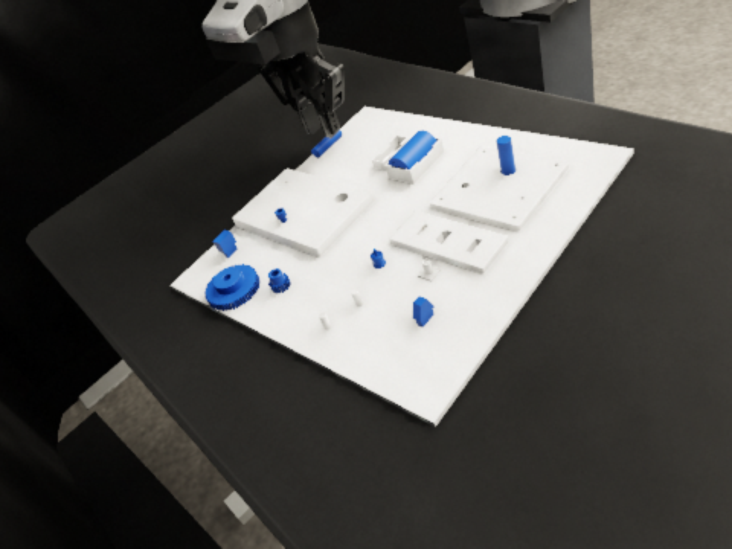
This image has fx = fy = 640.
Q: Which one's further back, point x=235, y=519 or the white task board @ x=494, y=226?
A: It would be point x=235, y=519.
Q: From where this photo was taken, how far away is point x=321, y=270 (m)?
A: It's 0.693m away.
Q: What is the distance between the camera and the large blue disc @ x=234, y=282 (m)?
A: Its depth is about 0.687m.
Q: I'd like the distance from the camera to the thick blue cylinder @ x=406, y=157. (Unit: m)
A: Looks like 0.745m.
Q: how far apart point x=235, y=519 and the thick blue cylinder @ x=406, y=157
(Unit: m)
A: Just about 0.992m.
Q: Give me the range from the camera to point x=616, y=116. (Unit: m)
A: Approximately 0.749m.
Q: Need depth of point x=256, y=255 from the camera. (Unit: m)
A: It's 0.744m away.
